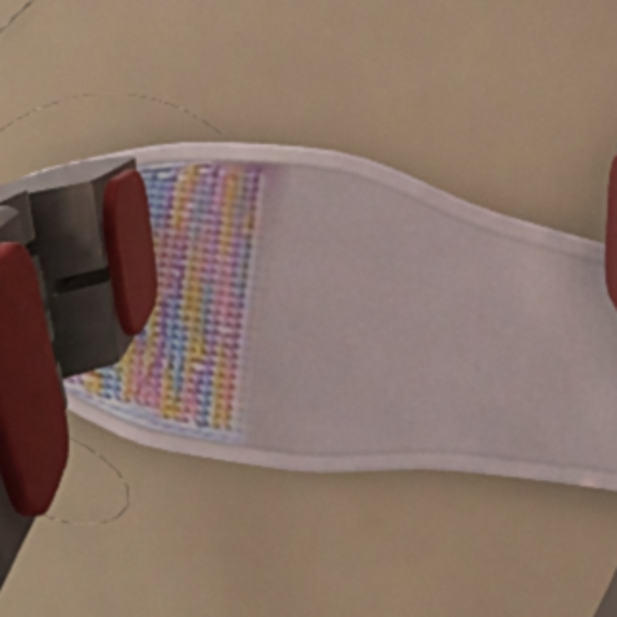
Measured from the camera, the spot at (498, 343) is 15.5 cm away.
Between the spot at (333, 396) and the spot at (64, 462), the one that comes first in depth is the spot at (64, 462).
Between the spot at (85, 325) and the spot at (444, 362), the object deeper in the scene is the spot at (444, 362).
